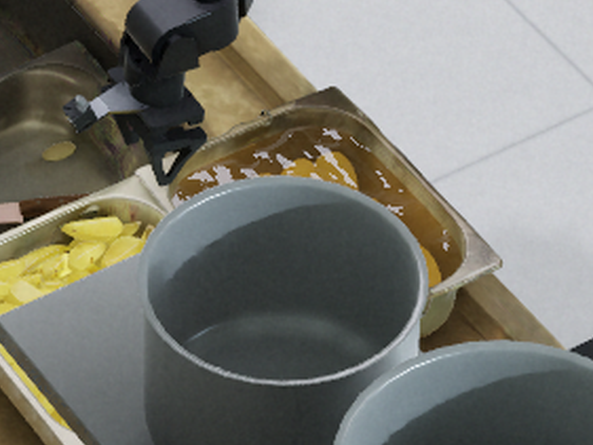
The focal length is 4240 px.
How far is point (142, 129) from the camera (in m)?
4.411
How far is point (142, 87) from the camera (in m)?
4.396
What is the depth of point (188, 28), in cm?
435.0
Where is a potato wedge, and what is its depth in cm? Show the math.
Location: (81, 228)
Edges: (63, 229), (122, 229)
Apparent size = 122 - 63 = 59 px
True size ~ 6.3 cm
Distance from the camera = focal length * true size / apparent size = 4240 * 6.3 / 59 = 452.7 cm
